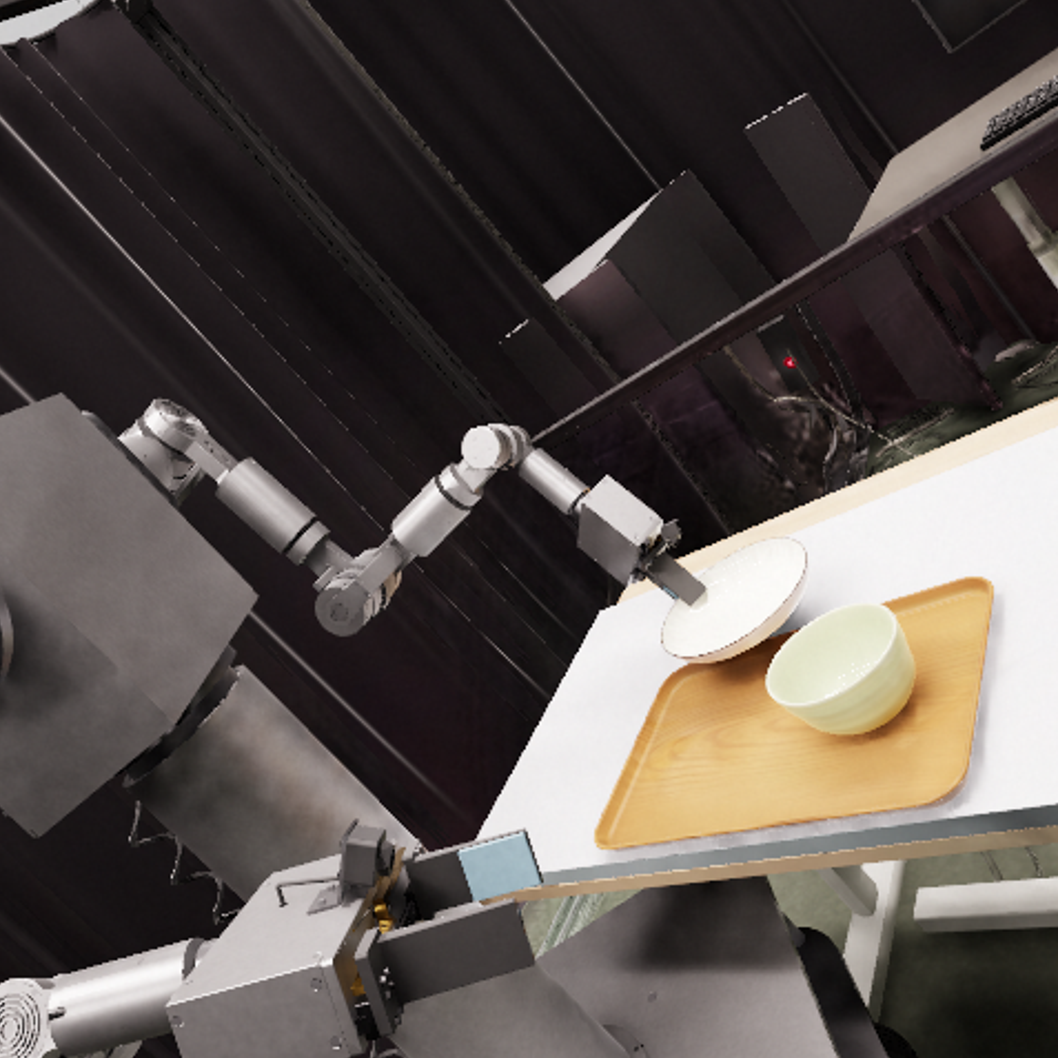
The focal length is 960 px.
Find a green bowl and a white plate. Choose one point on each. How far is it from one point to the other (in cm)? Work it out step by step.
Green bowl: at (875, 679), depth ≈ 76.9 cm
White plate: at (706, 635), depth ≈ 105.8 cm
Gap across the image ≈ 5.0 cm
Depth gap = 105.8 − 76.9 = 28.9 cm
Distance = √(gap across the image² + depth gap²) = √(5.0² + 28.9²) = 29.3 cm
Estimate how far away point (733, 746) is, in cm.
93.8
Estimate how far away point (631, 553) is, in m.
1.10
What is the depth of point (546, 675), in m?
2.45
